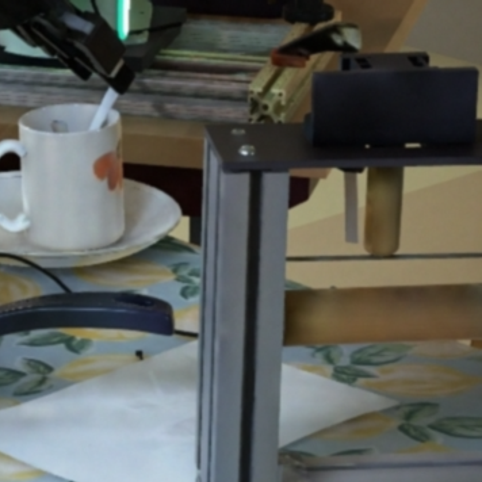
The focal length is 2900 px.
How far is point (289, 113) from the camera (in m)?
2.802
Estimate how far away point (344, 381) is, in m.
2.105
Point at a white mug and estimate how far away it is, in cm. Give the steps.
Position in the image: (68, 202)
Edge pixels: (48, 105), (52, 250)
Apparent size = √((52 - 48)² + (250 - 105)²) = 145 px
Actual size ≈ 12.4 cm
Distance = focal length × actual size / apparent size = 2900 × 12.4 / 145 = 248.0 cm
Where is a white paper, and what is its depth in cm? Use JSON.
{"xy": [113, 408], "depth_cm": 204.0}
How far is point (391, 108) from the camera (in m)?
1.730
